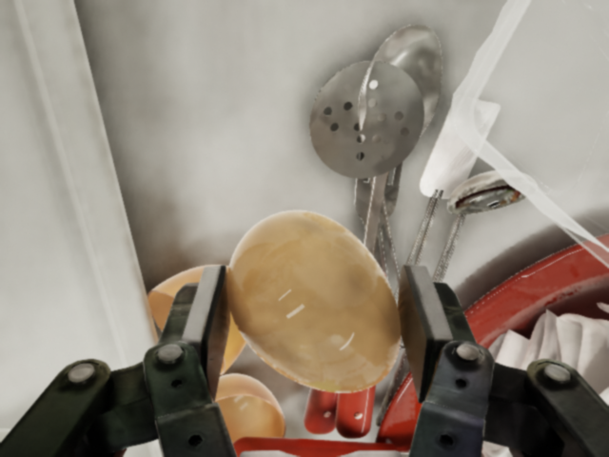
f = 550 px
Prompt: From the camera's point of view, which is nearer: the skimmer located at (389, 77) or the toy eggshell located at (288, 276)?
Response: The toy eggshell.

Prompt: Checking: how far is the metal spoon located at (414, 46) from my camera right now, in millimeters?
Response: 203 millimeters.

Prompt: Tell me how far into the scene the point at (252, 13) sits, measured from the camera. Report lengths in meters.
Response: 0.196 meters.

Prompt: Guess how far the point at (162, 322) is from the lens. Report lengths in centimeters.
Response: 23.4 centimeters.

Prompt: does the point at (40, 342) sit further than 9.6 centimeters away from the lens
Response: Yes.

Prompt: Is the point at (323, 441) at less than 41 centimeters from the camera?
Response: Yes.

